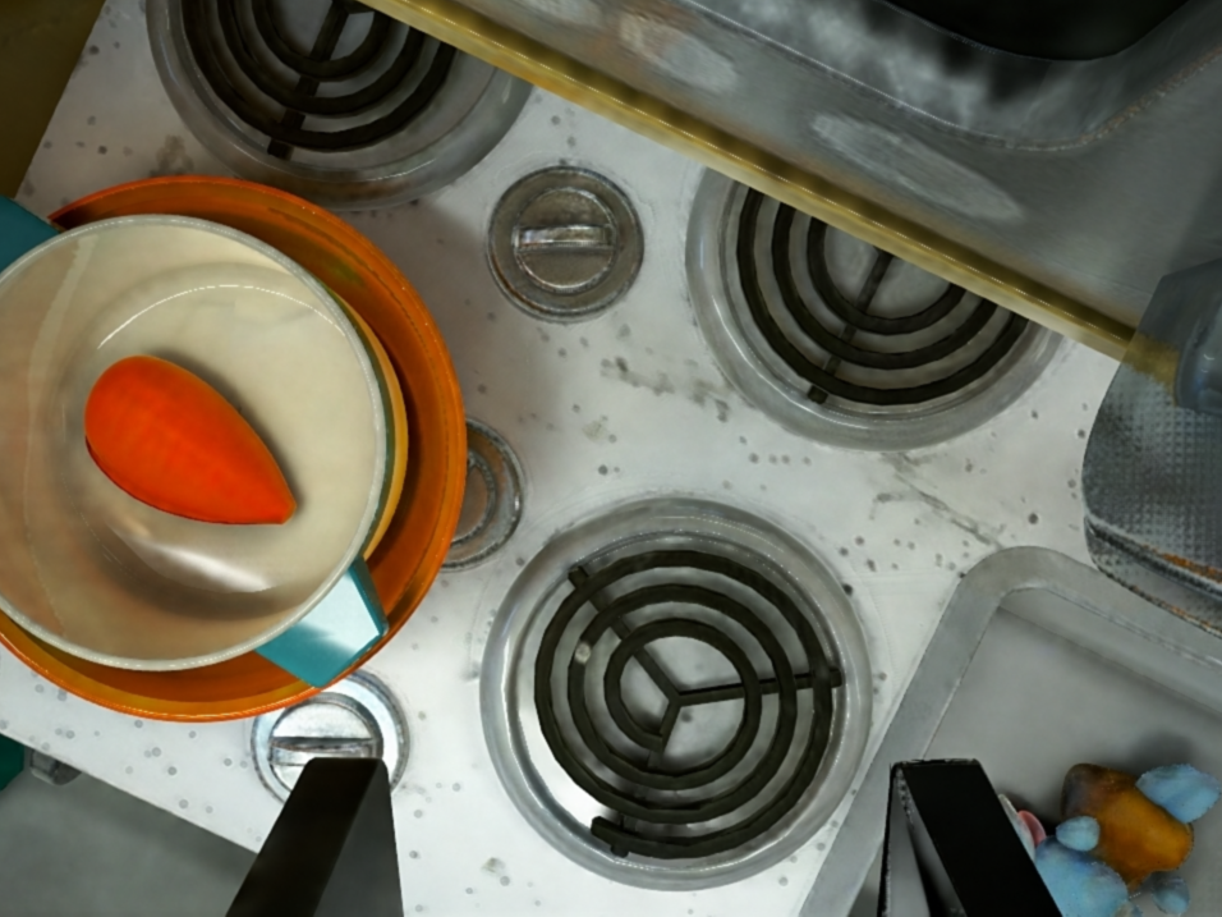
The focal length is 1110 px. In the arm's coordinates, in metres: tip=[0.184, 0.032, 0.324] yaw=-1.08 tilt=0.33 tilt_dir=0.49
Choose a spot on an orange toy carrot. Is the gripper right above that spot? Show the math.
Orange toy carrot: at (173, 452)
Spot straight below the gripper: (644, 545)
Error right in the image ≈ -0.142 m
Error up in the image ≈ 0.033 m
Image right, in the arm's axes = (cos(yaw), sin(yaw)) = (cos(-1.08), sin(-1.08)) = (0.471, -0.882)
Image up, in the arm's axes = (-sin(yaw), cos(yaw)) = (0.882, 0.471)
Move = error right × image right + error up × image up = -0.142 × (0.471, -0.882) + 0.033 × (0.882, 0.471) = (-0.038, 0.141) m
Goal = tip + move = (0.184, 0.032) + (-0.038, 0.141) = (0.146, 0.173) m
Length of the move = √((-0.038)² + 0.141²) = 0.146 m
Lined up (within 0.02 m)? 0.146 ≥ 0.02, so no
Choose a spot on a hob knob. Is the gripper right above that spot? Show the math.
Hob knob: at (559, 224)
Spot straight below the gripper: (644, 545)
Error right in the image ≈ -0.028 m
Error up in the image ≈ 0.108 m
Image right, in the arm's axes = (cos(yaw), sin(yaw)) = (cos(-1.08), sin(-1.08)) = (0.471, -0.882)
Image up, in the arm's axes = (-sin(yaw), cos(yaw)) = (0.882, 0.471)
Move = error right × image right + error up × image up = -0.028 × (0.471, -0.882) + 0.108 × (0.882, 0.471) = (0.082, 0.076) m
Goal = tip + move = (0.184, 0.032) + (0.082, 0.076) = (0.266, 0.108) m
Length of the move = √(0.082² + 0.076²) = 0.112 m
Lined up (within 0.02 m)? 0.112 ≥ 0.02, so no
